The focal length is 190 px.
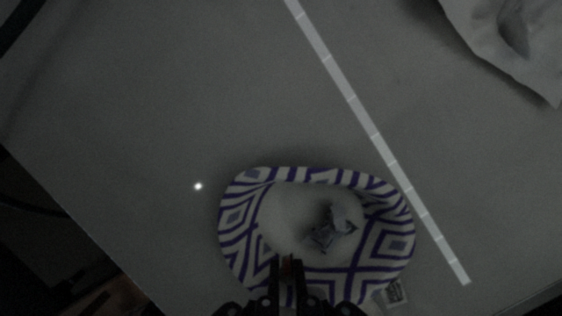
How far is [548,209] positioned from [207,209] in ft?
1.11

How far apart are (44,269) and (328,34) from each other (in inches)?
76.61

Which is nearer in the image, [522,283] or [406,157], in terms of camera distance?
[406,157]

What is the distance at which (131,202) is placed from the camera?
187 mm

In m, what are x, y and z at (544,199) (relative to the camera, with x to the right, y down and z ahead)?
(0.261, 0.041, 0.188)

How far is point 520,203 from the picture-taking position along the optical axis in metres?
0.19

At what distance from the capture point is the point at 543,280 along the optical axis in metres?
0.20

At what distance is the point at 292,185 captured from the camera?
0.588 feet

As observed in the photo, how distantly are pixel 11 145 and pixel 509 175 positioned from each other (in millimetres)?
472

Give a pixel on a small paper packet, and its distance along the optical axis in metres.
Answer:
(389, 293), 0.201 metres

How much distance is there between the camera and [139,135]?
176 millimetres

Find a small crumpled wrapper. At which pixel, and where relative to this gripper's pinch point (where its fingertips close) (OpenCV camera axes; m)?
[330,233], offset (0.040, -0.024, 0.016)

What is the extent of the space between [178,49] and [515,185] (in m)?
0.34

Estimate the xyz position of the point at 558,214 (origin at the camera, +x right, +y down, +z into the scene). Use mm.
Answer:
(278, 57, 191)

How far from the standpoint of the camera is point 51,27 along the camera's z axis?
0.16 meters

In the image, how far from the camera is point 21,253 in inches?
44.80

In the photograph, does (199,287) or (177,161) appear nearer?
(177,161)

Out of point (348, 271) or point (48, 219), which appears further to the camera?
point (48, 219)

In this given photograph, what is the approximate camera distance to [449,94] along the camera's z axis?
0.17 meters
